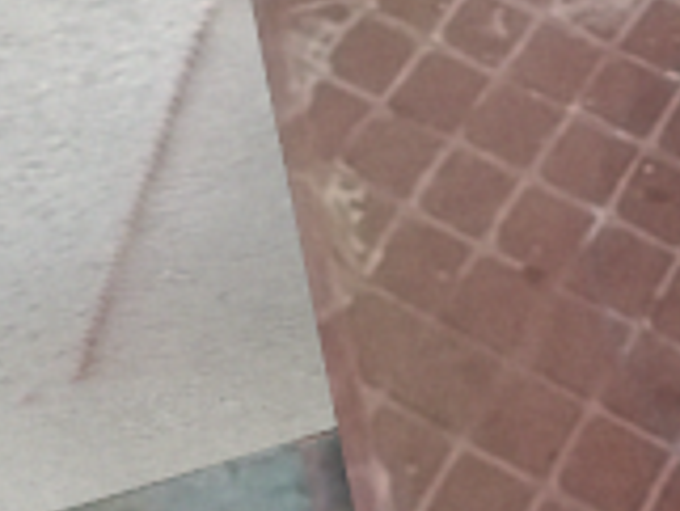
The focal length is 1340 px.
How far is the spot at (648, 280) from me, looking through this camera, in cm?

~33.2cm

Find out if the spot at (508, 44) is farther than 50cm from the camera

nope

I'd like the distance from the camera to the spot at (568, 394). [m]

~0.324m

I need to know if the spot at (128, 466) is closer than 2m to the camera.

yep

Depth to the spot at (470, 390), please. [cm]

~33.0cm

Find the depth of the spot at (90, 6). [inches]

~16.5in

